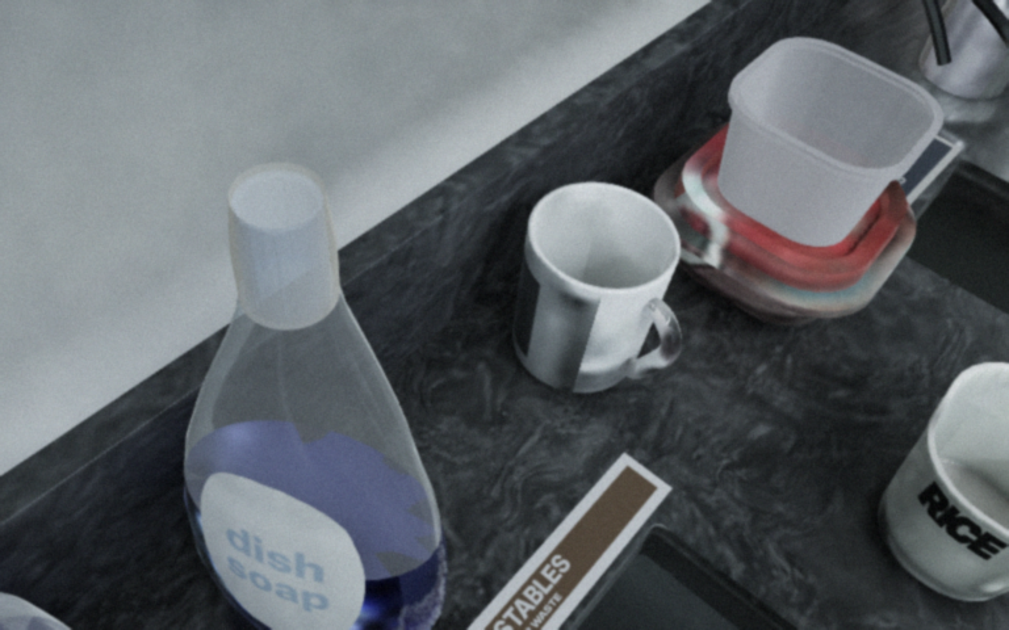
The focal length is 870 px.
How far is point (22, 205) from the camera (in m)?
0.28
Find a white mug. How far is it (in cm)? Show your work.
Pixel: (585, 319)
Endpoints: (597, 182), (597, 390)
Size in the image = 390 - 182 = 208 px
Actual size ≈ 12.0 cm
Distance from the camera = focal length · actual size / size in the image = 870 · 12.0 / 208 = 50.2 cm
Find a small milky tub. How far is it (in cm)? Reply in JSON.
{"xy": [807, 169], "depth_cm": 48.3}
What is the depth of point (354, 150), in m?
0.40
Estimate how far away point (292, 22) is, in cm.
32.1
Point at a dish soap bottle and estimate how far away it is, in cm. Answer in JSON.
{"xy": [331, 432], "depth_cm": 26.5}
